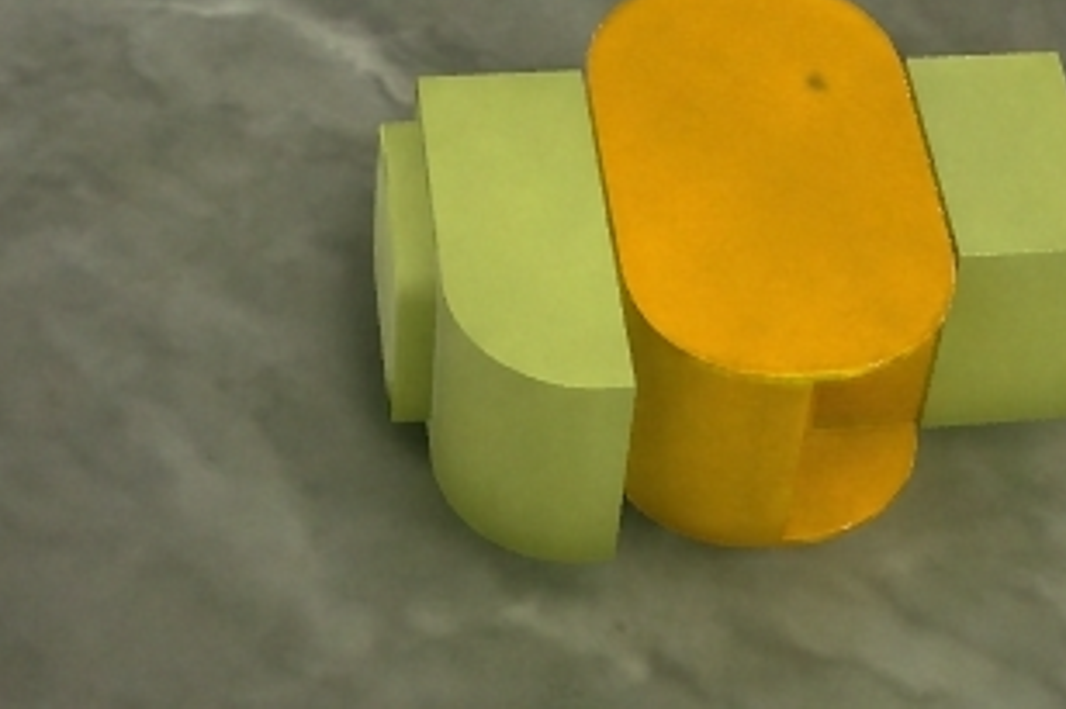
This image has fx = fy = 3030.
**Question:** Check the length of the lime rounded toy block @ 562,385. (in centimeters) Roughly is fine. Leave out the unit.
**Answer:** 6

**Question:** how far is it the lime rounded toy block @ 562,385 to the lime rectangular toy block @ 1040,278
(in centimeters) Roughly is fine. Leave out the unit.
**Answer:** 6

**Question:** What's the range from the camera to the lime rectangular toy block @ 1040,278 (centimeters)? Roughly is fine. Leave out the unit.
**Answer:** 35

